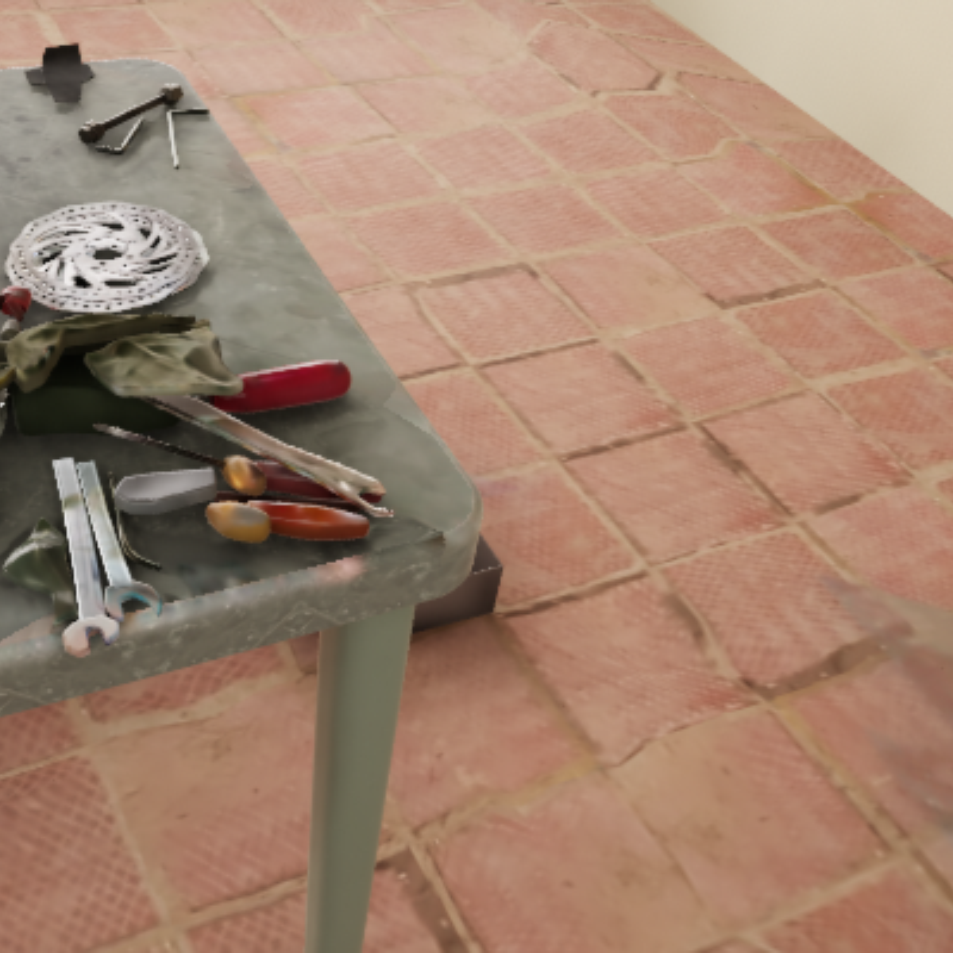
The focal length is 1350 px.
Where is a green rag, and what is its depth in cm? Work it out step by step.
Position in the image: (165, 360)
Opposite edges: (44, 324), (72, 433)
Apparent size = √((72 − 44)² + (433 − 324)²) = 113 px
True size ≈ 8.1 cm
Depth = focal length × true size / apparent size = 1350 × 8.1 / 113 = 96.8 cm
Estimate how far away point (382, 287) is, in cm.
247.1
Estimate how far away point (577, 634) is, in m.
1.848
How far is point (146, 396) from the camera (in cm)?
94.1
